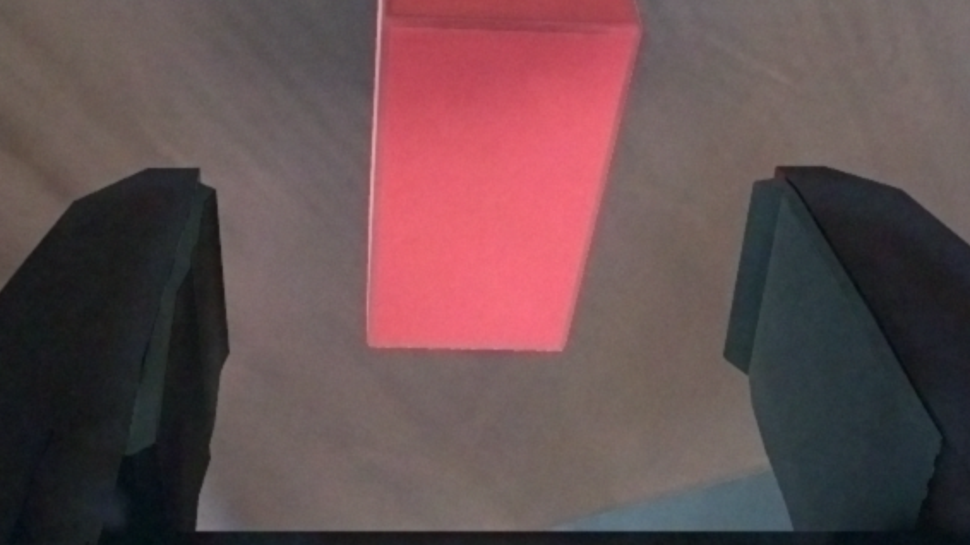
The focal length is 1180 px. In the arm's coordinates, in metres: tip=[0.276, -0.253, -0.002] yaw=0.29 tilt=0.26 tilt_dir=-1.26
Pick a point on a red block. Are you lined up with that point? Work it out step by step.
Red block: at (472, 249)
Going straight down, the gripper lands at: (467, 85)
Offset right in the image ≈ 0.002 m
Offset up in the image ≈ -0.029 m
Image right, in the arm's axes = (cos(yaw), sin(yaw)) = (cos(0.29), sin(0.29)) = (0.958, 0.286)
Image up, in the arm's axes = (-sin(yaw), cos(yaw)) = (-0.286, 0.958)
Move = offset right * image right + offset up * image up = 0.002 * (0.958, 0.286) + (-0.029) * (-0.286, 0.958) = (0.010, -0.027) m
Target = tip + move = (0.276, -0.253) + (0.010, -0.027) = (0.286, -0.280) m
Length of the move = sqrt(0.010^2 + (-0.027)^2) = 0.029 m
Lined up (within 0.02 m)? 0.029 >= 0.02, so no
